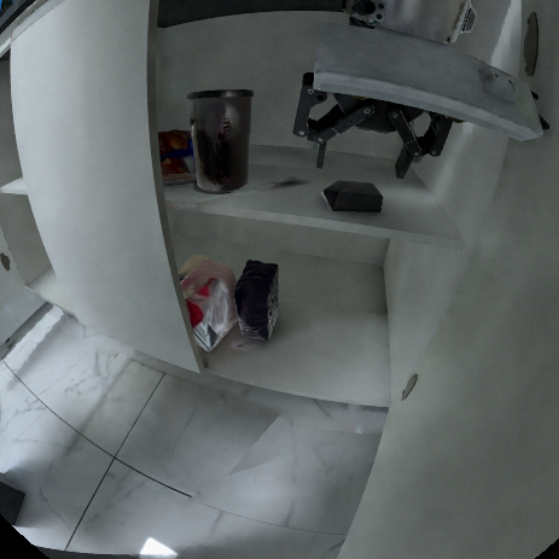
Question: whats closer to the camera the white cabinet door at (80,161) or the dark packet at (260,304)
A. the dark packet
B. the white cabinet door
Answer: B.

Question: Please report the distance between the lens and point (496,172).
A. 11 cm
B. 20 cm
Answer: B.

Question: Is the dark box at (359,203) at less than 74 cm from the camera?
A. Yes
B. No
Answer: A.

Question: For point (493,222) and point (485,329), how much farther from the camera is the first?
A. 3 cm
B. 5 cm
Answer: A.

Question: what depth is point (362,141) at
A. 60 cm
B. 97 cm
Answer: A.

Question: What's the depth to point (57,246)?
A. 41 cm
B. 23 cm
Answer: A.

Question: Find the distance between point (16,220) and the camera.
A. 33 cm
B. 56 cm
Answer: B.

Question: Report the depth value at point (137,220).
A. 50 cm
B. 31 cm
C. 129 cm
D. 80 cm
Answer: B.

